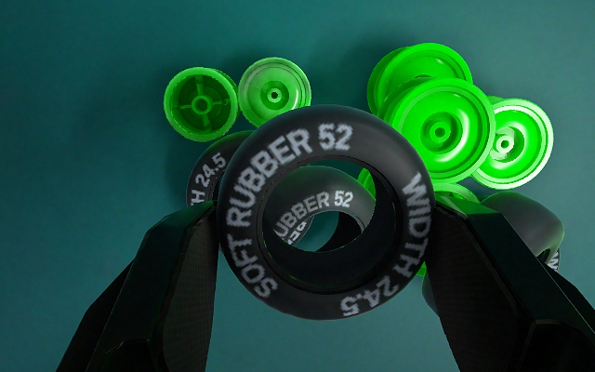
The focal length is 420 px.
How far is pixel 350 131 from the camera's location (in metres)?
0.085

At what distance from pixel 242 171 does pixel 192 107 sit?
7.5 centimetres

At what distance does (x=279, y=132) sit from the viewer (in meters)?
0.085

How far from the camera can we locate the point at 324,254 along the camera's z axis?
113mm

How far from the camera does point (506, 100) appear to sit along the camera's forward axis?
15.0 centimetres

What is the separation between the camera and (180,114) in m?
0.162

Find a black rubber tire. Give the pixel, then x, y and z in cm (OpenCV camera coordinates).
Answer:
[366, 139], at (1.4, -0.9, 8.5)

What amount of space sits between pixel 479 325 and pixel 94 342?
0.202ft

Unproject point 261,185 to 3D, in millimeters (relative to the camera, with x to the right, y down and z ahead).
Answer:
(-7, 0, 86)

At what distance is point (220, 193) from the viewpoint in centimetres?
9.0

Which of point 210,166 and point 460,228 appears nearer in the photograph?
point 460,228

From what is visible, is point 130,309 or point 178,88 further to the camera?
point 178,88

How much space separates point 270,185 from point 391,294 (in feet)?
0.123

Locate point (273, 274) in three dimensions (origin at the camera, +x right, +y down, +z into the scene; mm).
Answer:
(-5, 19, 92)

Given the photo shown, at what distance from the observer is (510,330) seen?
60 mm

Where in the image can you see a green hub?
(199,97)

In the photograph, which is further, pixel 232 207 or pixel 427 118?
pixel 427 118

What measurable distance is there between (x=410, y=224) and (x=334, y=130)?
0.086 feet

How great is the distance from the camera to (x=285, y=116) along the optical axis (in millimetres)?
89
